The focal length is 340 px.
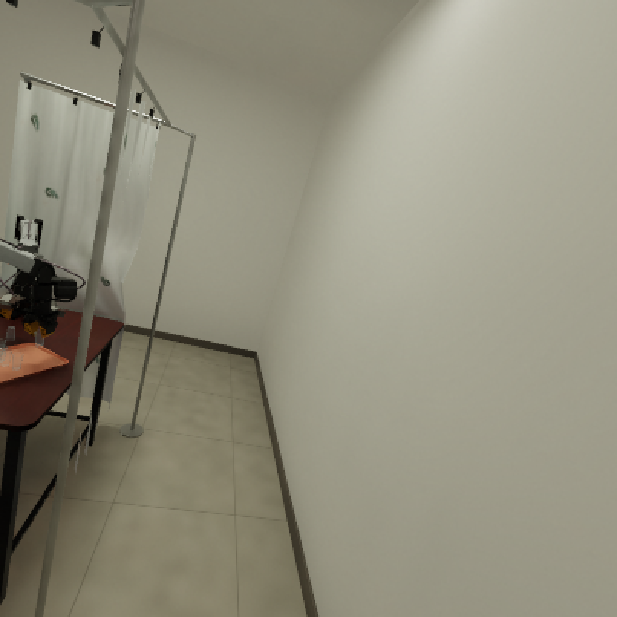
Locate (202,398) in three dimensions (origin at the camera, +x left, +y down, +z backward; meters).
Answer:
(0.879, 0.743, -2.685)

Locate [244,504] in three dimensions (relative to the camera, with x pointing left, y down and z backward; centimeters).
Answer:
(36.7, 107.2, -181.3)

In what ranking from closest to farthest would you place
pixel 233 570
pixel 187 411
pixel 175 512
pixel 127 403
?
pixel 233 570 → pixel 175 512 → pixel 127 403 → pixel 187 411

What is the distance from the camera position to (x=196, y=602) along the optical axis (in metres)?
1.275

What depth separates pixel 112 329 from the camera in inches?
64.45

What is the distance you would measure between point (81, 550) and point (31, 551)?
0.177 m

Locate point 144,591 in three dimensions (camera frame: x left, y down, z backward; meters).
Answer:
(0.640, 1.095, -1.241)

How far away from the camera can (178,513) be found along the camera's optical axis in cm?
161.4

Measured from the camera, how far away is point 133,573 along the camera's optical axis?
1287mm

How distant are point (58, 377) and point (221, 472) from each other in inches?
46.55

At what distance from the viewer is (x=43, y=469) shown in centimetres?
157.6

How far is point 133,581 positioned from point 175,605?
189 mm

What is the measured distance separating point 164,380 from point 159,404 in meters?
0.381

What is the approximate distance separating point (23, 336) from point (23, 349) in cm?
13.9

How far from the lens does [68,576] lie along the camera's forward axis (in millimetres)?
1191

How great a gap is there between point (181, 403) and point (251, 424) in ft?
1.846

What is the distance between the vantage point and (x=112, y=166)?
66.7cm

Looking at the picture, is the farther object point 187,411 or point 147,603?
point 187,411

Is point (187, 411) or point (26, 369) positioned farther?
point (187, 411)

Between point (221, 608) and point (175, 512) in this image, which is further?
point (175, 512)

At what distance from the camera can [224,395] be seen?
2843 mm

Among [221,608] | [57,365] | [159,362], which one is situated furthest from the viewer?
[159,362]

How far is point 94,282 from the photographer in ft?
2.336
